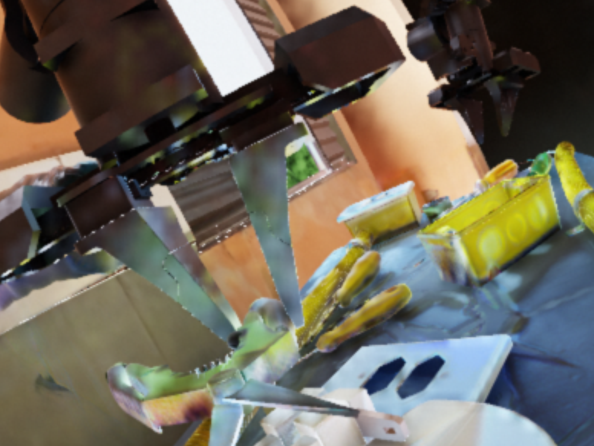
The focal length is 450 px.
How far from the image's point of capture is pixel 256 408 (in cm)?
27.4

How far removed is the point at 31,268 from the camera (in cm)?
18.2

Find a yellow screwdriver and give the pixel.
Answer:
(372,319)

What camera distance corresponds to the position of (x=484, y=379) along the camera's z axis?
191mm

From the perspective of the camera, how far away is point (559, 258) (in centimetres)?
29.3

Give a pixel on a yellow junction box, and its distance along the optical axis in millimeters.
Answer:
[484, 223], 318 millimeters

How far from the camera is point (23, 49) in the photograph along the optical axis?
184 millimetres

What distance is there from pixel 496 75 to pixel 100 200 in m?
0.575

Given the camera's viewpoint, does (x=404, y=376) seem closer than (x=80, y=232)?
No

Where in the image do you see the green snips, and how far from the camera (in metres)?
(267,345), 0.134 metres

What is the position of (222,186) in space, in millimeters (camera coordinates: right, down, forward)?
(-137, -69, 834)

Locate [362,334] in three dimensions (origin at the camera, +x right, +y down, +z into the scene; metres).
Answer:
(0.052, 0.086, 0.347)

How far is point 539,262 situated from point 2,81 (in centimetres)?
37.0

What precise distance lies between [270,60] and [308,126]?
22.1 cm

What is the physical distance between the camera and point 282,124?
163 millimetres

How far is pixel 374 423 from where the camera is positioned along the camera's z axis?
7.02 inches

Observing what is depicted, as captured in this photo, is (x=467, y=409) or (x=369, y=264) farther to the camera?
(x=369, y=264)

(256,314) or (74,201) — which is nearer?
(74,201)

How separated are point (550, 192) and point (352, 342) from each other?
0.203 m

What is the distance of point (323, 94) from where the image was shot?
0.575 feet
